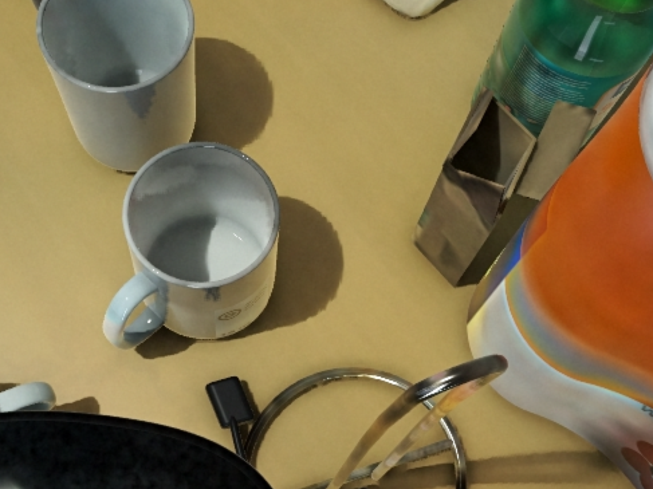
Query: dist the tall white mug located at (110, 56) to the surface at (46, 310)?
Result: 17 centimetres.
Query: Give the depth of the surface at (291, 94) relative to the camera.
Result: 68 centimetres.
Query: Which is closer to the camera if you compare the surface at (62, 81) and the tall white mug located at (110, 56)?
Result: The surface at (62, 81).
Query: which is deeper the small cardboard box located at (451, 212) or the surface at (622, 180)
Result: The small cardboard box located at (451, 212).
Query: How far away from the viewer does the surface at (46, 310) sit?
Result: 61 centimetres.
